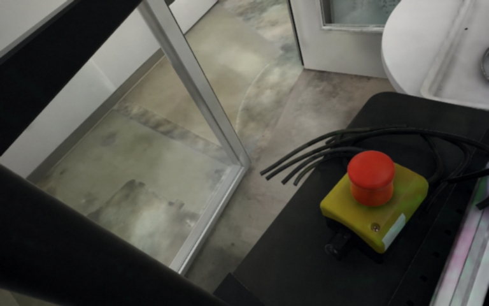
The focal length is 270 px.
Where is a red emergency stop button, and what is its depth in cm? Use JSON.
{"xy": [365, 183], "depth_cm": 22.4}
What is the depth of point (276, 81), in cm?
199.5
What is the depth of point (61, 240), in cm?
11.1
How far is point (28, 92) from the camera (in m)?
0.124
